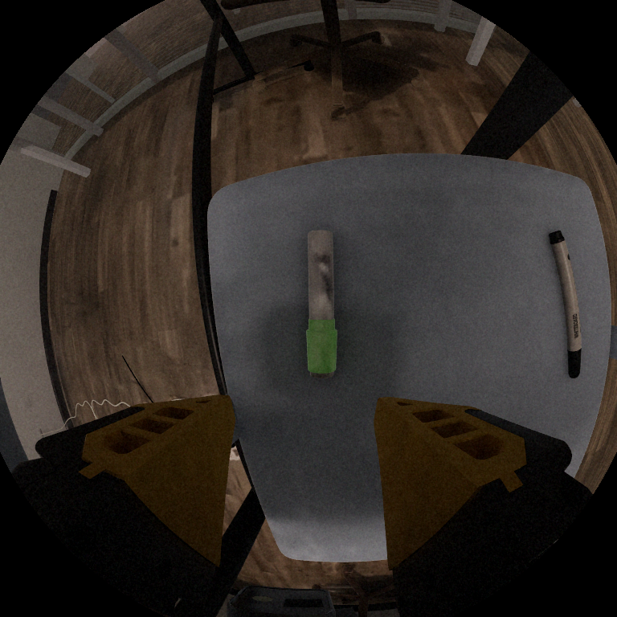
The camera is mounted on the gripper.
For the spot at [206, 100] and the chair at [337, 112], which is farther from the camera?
The chair at [337, 112]
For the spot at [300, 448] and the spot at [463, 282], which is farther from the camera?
The spot at [300, 448]
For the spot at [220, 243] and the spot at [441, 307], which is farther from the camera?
The spot at [220, 243]
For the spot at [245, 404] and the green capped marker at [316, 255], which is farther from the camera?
The spot at [245, 404]
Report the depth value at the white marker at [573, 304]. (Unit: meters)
Roughly 0.110 m
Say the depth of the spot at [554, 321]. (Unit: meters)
Roughly 0.126 m
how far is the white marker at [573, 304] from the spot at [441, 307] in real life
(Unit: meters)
Roughly 0.144 m
